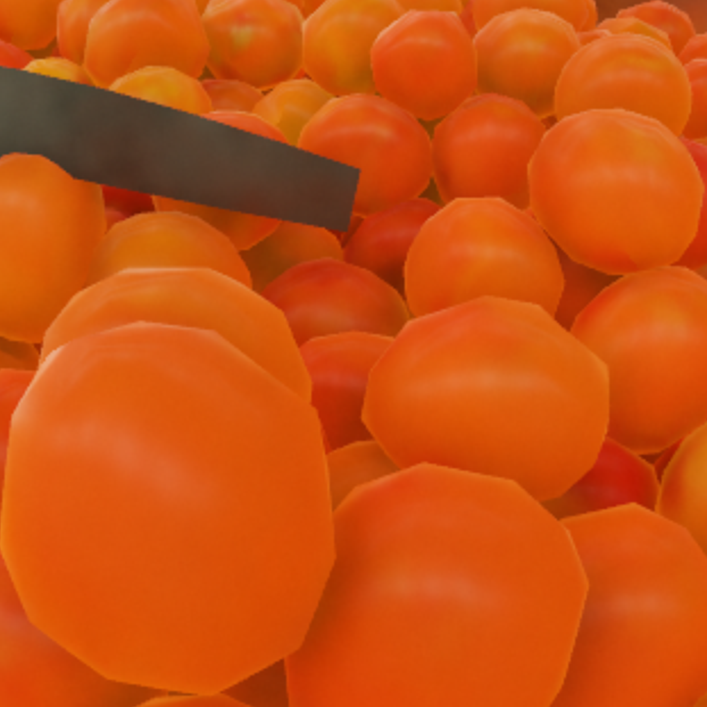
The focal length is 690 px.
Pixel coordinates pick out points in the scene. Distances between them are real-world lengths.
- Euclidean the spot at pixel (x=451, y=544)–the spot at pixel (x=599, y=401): 1.4 inches
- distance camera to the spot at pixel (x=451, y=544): 2.0 inches
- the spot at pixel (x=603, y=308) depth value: 4.0 inches
